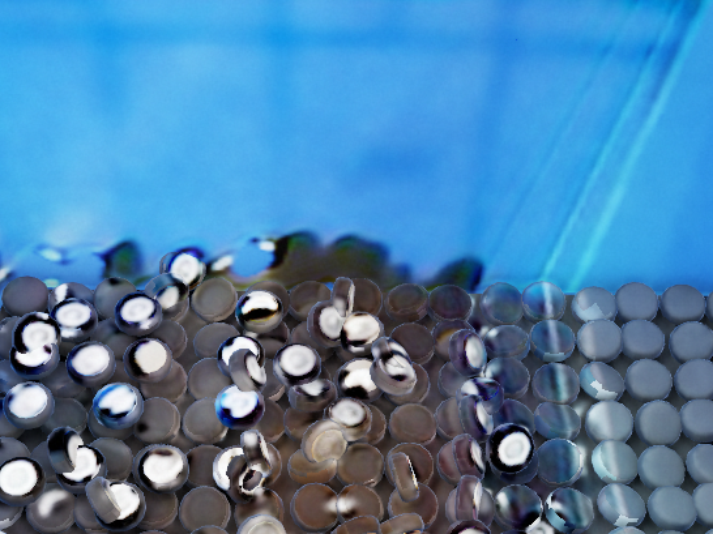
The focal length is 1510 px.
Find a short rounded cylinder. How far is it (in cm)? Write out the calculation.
Pixel: (140, 311)
Edges: (113, 314), (161, 314)
Apparent size = 161 - 113 = 48 px
Actual size ~ 3.3 cm
Depth = focal length * actual size / apparent size = 1510 * 3.3 / 48 = 103.8 cm
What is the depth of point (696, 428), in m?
1.06
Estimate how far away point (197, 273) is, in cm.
109.0
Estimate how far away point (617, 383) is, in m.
1.08
